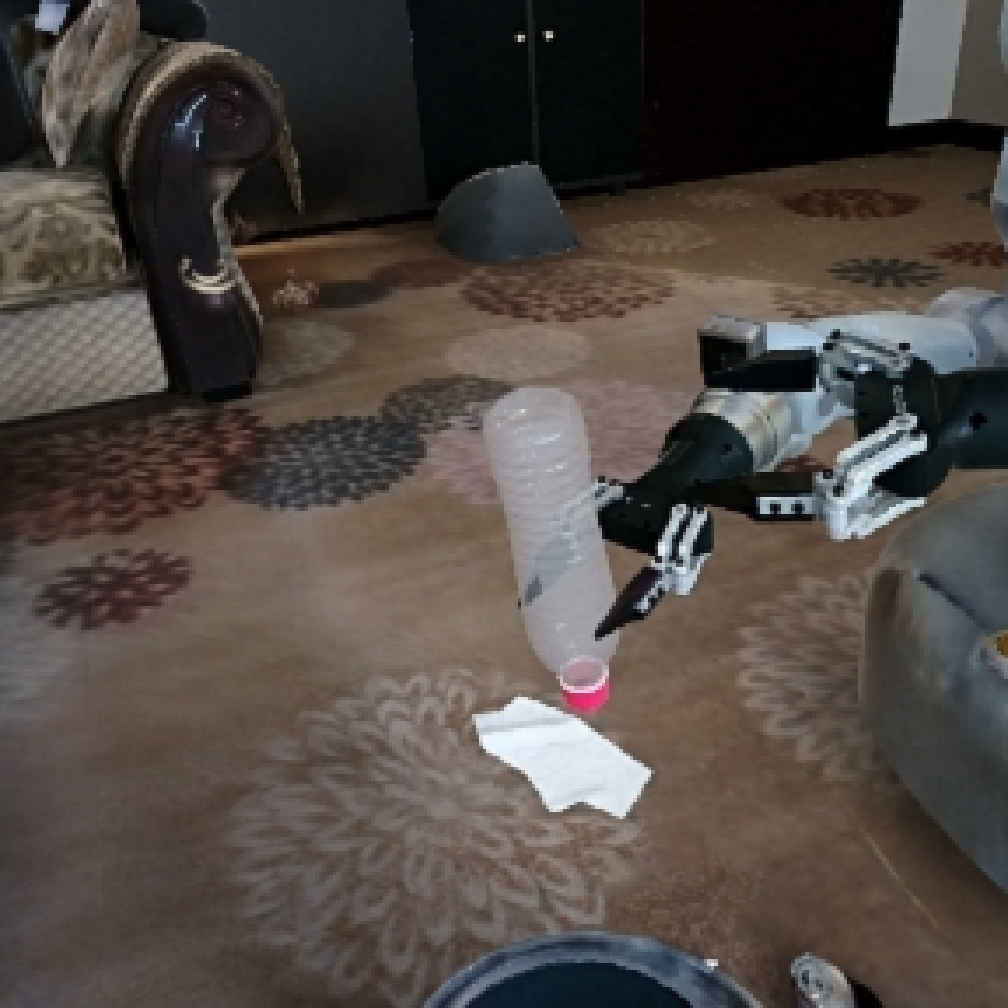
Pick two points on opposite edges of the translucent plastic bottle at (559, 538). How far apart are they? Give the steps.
Real span ~ 5.4 cm
Opposite edges: (511, 549), (601, 529)
Span in pixels = sqrt((601 - 511)**2 + (549 - 529)**2) = 92 px
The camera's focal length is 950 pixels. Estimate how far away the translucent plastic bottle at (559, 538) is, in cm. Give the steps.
Depth = focal length * real span / span in pixels = 950 * 5.4 / 92 = 55.8 cm
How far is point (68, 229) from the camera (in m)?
1.72
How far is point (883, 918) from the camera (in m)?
0.87
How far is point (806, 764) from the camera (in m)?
1.04
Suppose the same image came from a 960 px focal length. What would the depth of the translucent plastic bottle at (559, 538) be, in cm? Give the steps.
Depth = focal length * real span / span in pixels = 960 * 5.4 / 92 = 56.3 cm
